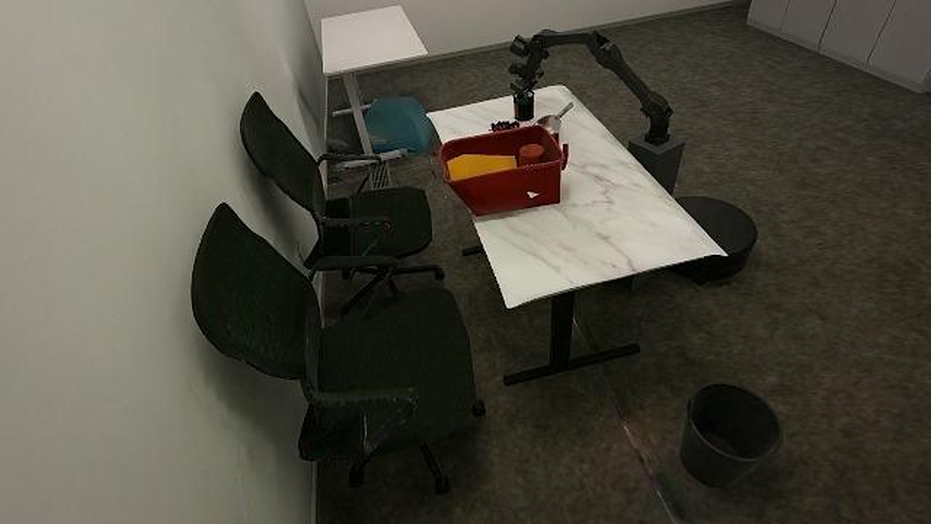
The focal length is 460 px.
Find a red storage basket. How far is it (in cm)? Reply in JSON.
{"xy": [536, 179], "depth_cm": 138.1}
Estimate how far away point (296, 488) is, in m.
1.412
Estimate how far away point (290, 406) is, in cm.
151.8
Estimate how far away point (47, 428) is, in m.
0.612
